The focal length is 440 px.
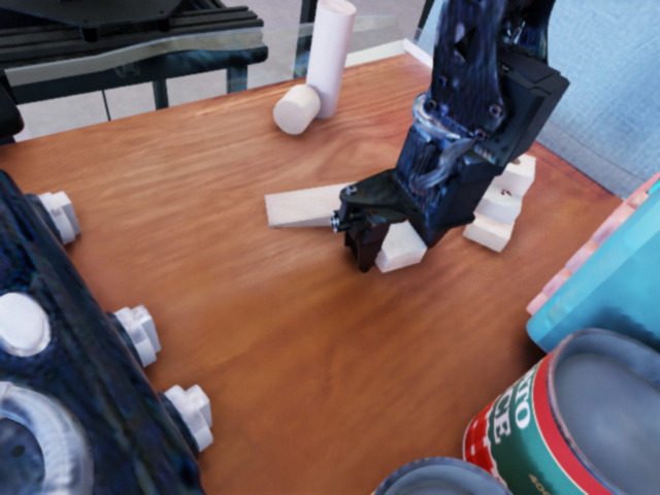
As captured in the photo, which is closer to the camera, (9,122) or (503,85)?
(503,85)

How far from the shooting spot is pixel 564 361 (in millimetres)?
183

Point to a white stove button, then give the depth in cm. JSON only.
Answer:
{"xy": [18, 320], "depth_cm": 17.9}

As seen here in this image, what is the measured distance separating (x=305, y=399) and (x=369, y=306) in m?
0.070

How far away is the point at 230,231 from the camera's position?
0.288 meters

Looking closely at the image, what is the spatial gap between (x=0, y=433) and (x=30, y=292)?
6.1 centimetres

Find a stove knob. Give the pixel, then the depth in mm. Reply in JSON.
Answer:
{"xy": [197, 414], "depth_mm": 181}

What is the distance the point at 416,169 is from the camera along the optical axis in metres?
0.213

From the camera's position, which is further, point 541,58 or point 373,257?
point 373,257

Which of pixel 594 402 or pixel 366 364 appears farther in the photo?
pixel 366 364

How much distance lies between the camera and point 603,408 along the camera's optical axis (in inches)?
6.77

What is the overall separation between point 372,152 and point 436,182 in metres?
0.183

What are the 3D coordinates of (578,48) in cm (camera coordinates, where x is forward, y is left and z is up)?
(51.8, -29.1, 23.3)

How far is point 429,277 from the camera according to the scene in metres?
0.292

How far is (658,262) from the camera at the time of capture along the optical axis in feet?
0.582

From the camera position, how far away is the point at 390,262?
280 millimetres

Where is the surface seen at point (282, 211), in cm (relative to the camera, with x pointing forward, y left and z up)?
(30.2, 3.3, 2.4)

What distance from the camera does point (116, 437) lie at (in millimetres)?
161

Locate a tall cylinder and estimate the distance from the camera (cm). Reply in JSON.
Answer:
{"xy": [335, 14], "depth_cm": 32.4}

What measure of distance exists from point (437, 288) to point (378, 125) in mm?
178
